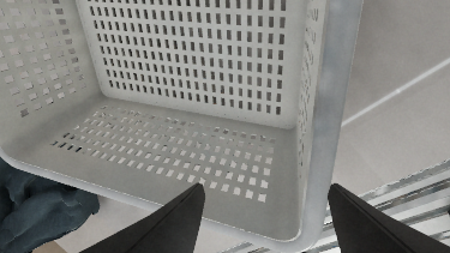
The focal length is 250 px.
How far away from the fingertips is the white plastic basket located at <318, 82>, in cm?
6 cm

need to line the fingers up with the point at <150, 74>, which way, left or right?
left

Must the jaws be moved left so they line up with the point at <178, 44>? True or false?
true

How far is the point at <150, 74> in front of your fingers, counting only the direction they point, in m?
0.18 m

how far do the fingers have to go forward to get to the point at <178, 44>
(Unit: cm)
18 cm

